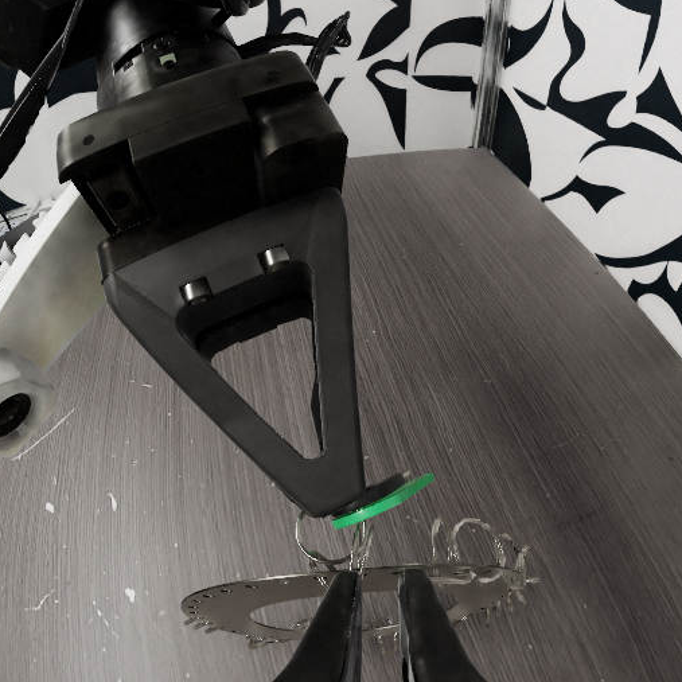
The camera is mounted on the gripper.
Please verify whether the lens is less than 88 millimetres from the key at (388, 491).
no
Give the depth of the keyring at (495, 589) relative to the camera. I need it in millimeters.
approximately 159 millimetres
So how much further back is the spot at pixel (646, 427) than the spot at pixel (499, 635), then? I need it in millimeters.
approximately 94 millimetres
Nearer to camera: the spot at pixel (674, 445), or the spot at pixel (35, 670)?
the spot at pixel (35, 670)
